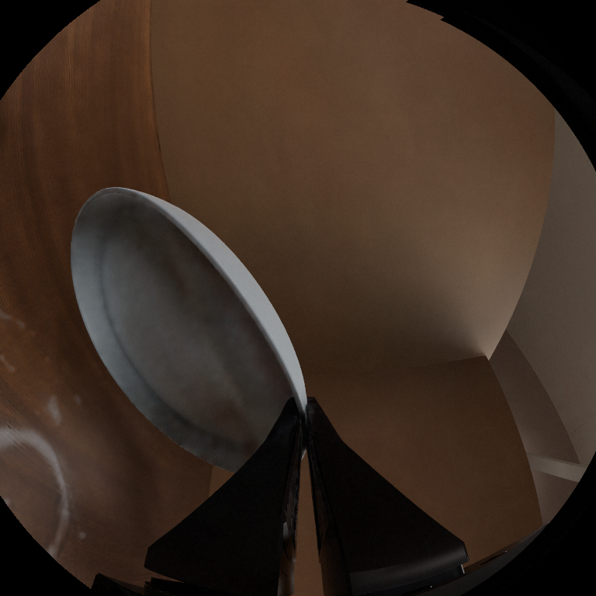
**Question:** Okay, the spot at pixel [245, 223] versus the plate near [176, 296]: which one's closer to the camera?
**Answer:** the plate near [176, 296]

**Question:** How far apart, point to point, are the plate near [176, 296] and the spot at pixel [531, 174]? Give it in inches. Round it. Spell it out.
**Answer:** twenty-four inches

**Question:** From where the camera is, is the spot at pixel [531, 174] the more distant one compared to the spot at pixel [313, 39]?
**Answer:** yes

